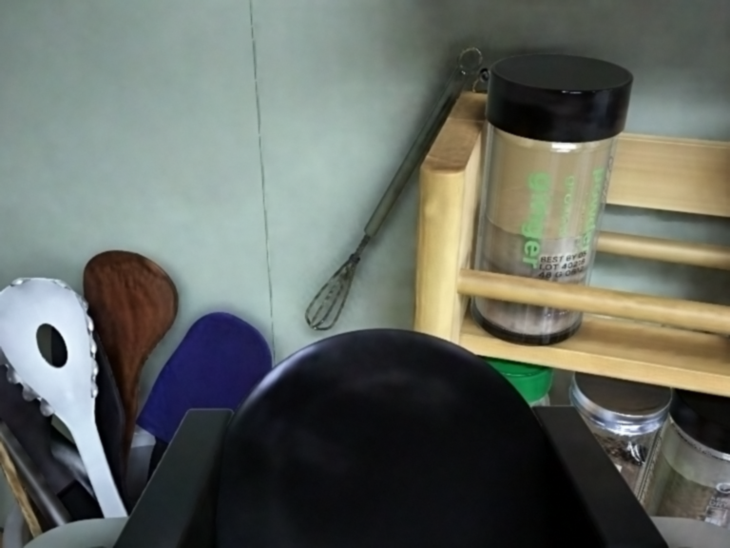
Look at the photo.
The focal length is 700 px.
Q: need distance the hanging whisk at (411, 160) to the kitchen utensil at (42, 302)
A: 24.5 centimeters
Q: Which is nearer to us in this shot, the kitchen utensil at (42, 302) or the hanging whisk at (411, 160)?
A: The hanging whisk
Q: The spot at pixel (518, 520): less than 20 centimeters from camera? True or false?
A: True
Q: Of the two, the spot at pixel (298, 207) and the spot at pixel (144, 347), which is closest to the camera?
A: The spot at pixel (298, 207)
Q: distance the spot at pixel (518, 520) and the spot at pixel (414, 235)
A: 27.4 centimeters
